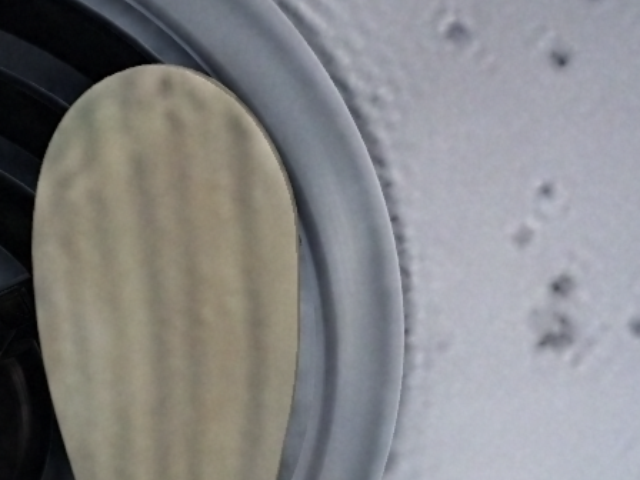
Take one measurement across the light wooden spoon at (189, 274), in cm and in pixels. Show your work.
Real size ~ 3.1 cm
Endpoints: (33, 274), (299, 274)
Size in the image = 299 - 33 = 266 px
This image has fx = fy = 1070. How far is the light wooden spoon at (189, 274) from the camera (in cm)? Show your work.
Depth = focal length * real size / size in the image = 1070 * 3.1 / 266 = 12.5 cm
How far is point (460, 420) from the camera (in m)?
0.15
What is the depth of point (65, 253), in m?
0.12
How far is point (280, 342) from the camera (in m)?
0.12
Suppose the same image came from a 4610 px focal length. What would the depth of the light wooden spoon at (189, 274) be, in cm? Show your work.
Depth = focal length * real size / size in the image = 4610 * 3.1 / 266 = 53.7 cm
